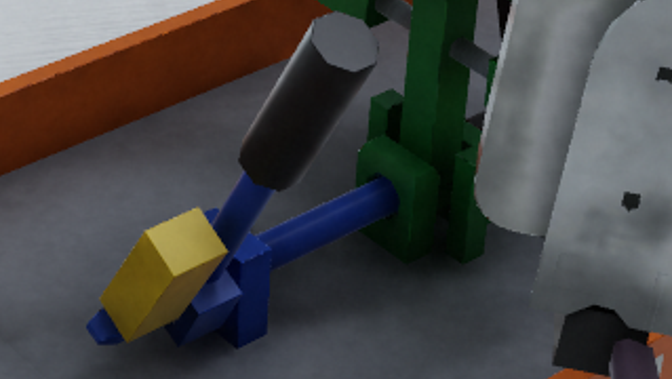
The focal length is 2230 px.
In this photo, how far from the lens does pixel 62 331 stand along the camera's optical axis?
1.835ft

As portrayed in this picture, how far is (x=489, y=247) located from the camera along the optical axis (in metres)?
0.600

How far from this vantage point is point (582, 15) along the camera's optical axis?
11.67 inches

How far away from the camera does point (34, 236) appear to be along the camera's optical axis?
591 millimetres

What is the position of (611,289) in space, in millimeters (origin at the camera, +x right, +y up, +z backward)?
(39, -14, -312)

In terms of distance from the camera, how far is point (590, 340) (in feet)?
1.040

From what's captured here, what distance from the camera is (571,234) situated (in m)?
0.309

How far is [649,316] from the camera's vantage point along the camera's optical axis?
31.4 cm

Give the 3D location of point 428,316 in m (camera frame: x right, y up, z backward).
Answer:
(0.024, -0.033, -0.573)

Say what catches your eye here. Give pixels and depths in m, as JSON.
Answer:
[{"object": "yellow block", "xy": [163, 260], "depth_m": 0.507}, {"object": "blue rod", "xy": [348, 213], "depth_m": 0.575}, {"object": "control stick", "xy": [336, 51], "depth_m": 0.467}]

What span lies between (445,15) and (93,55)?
0.112 m

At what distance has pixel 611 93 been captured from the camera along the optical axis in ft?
0.976
